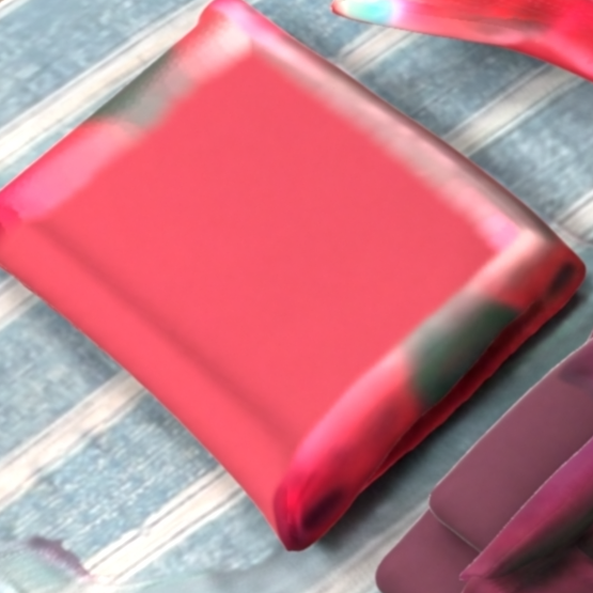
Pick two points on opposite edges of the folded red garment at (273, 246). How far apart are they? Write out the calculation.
True span ≈ 23.5 cm
Edges: (116, 92), (447, 416)
Span in pixels = √((447 − 116)² + (416 − 92)²) = 463 px
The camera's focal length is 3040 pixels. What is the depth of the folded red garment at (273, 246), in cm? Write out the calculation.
Distance from the camera = focal length × true span ÷ span in pixels = 3040 × 23.5 ÷ 463 = 154.3 cm
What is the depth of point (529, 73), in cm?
161.4
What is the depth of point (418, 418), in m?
1.462
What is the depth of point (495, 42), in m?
1.571
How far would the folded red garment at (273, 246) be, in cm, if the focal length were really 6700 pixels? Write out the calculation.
Distance from the camera = focal length × true span ÷ span in pixels = 6700 × 23.5 ÷ 463 = 340.1 cm
